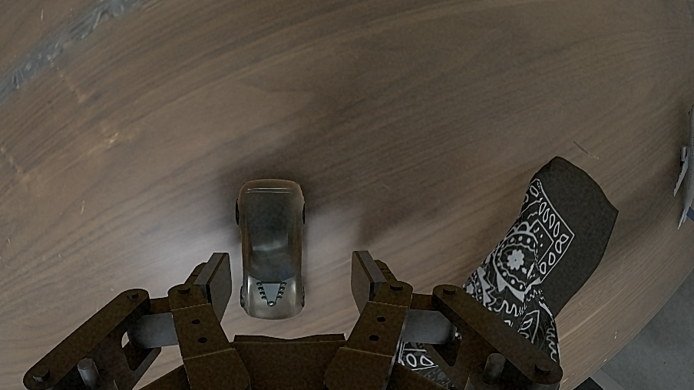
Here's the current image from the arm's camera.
Measure the width of the toy car from the image. (Unit: millimetres)
Answer:
about 31 mm
